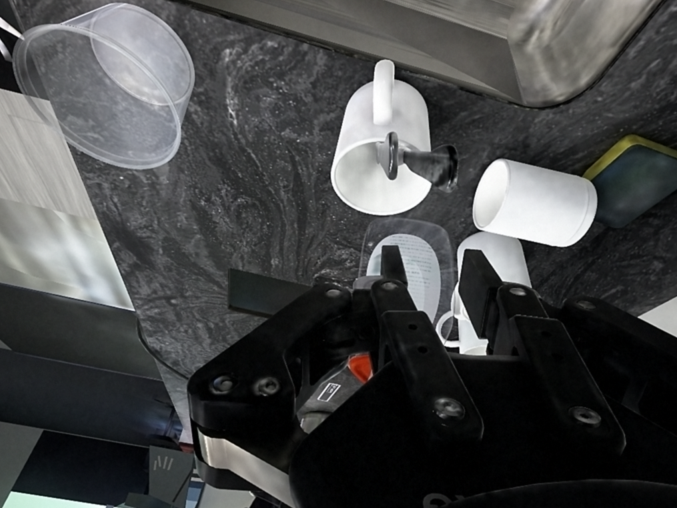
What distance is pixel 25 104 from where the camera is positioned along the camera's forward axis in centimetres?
145.8

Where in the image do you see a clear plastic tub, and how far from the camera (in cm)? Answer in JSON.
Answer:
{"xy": [111, 57], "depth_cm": 34.1}

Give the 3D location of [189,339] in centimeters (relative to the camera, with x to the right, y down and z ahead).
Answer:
(-32.2, 18.6, 84.0)

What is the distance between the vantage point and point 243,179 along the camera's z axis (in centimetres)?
44.1

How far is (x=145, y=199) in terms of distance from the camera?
49.0 centimetres

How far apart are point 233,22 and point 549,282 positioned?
46.5cm

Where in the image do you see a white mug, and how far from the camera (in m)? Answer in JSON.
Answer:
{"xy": [545, 221], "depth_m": 0.345}

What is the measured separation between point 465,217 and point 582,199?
4.94 inches

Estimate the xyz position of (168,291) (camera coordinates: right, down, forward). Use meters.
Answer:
(-0.297, 0.066, 0.677)

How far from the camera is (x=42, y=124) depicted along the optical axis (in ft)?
5.00

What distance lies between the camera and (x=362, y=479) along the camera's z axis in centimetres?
6.6

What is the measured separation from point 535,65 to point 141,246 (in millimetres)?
550

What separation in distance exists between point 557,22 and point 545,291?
310 millimetres

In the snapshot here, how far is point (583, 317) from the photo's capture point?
0.11m

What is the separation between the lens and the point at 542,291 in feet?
1.69

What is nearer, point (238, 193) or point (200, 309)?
point (238, 193)

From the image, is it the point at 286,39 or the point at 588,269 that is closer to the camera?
the point at 286,39

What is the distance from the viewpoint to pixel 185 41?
32.4 cm

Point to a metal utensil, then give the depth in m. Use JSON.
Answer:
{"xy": [429, 167], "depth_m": 0.192}
